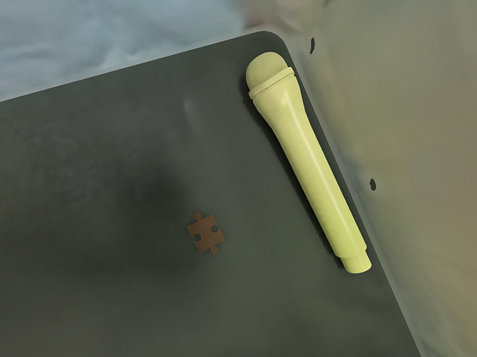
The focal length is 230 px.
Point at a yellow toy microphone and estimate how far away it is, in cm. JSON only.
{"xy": [332, 208], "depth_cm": 22.6}
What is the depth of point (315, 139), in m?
0.23
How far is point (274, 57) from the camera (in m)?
0.22
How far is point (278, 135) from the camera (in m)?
0.24
